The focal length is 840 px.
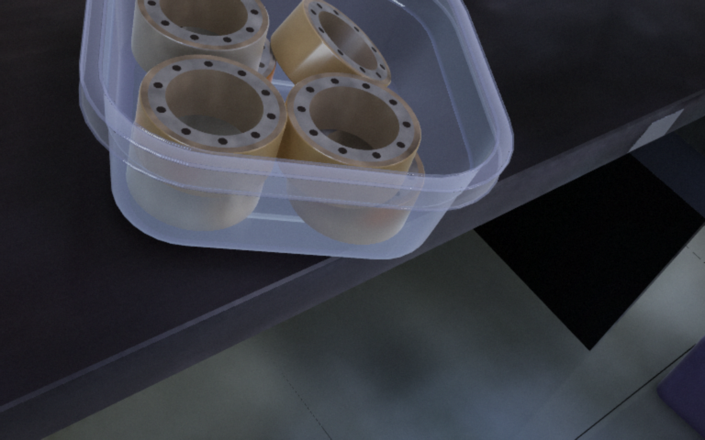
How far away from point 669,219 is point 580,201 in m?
0.135

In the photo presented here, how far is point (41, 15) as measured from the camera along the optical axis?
0.293 m

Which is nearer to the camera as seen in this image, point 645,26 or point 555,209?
point 645,26

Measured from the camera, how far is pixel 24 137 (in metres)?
0.253

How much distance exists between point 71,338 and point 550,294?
1.134 meters

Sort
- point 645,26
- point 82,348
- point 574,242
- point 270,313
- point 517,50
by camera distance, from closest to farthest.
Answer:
point 82,348 → point 270,313 → point 517,50 → point 645,26 → point 574,242

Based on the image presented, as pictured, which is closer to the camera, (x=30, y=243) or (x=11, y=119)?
(x=30, y=243)

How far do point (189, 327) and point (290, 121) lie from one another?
0.064 meters

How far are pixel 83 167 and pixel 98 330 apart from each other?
0.193 ft

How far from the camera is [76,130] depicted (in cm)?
26.1

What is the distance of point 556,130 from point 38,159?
0.645 feet

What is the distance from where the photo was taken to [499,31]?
0.374 metres

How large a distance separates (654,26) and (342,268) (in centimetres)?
24.5

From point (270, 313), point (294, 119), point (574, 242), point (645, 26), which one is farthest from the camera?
point (574, 242)

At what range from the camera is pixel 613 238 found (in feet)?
3.800

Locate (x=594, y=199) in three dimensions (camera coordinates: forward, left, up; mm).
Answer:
(1162, -336, 29)

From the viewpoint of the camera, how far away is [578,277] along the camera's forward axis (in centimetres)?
122.7

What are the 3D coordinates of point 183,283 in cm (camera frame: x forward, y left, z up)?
(23.4, 4.7, -1.8)

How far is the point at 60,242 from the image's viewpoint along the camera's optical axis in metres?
0.232

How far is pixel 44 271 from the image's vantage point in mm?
224

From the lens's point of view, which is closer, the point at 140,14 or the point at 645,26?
the point at 140,14

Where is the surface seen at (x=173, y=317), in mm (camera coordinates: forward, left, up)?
(226, 48, -26)

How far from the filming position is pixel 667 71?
1.290 ft
